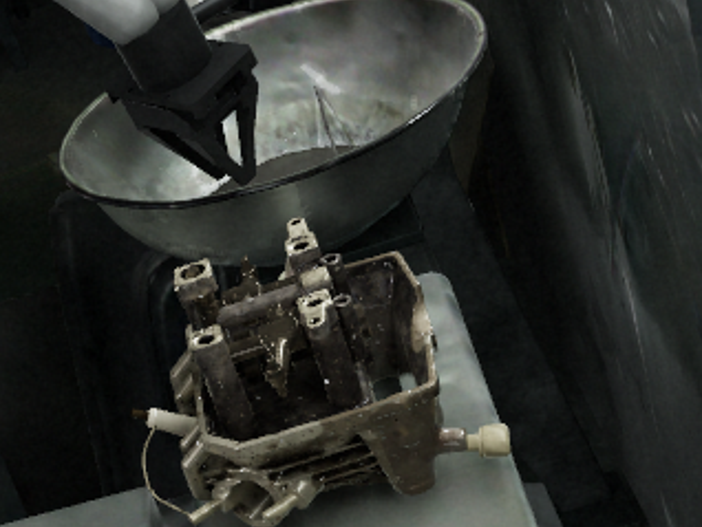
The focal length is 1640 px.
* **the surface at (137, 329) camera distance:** 1940 millimeters
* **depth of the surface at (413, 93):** 1228 millimeters
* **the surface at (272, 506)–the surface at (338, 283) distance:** 112 millimeters
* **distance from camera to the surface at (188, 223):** 1060 millimeters
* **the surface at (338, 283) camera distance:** 773 millimeters
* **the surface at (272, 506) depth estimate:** 729 millimeters
